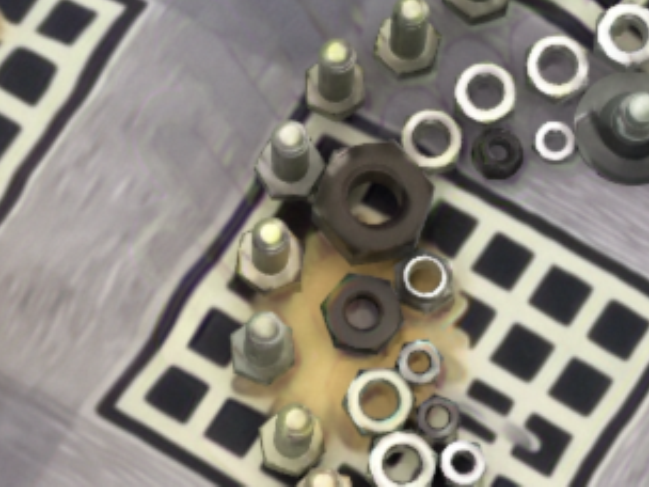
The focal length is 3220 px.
I'm about to grab the large dark nut near (400,174). How wide is it? [mm] Tell me briefly.
Answer: About 32 mm, judging by the image.
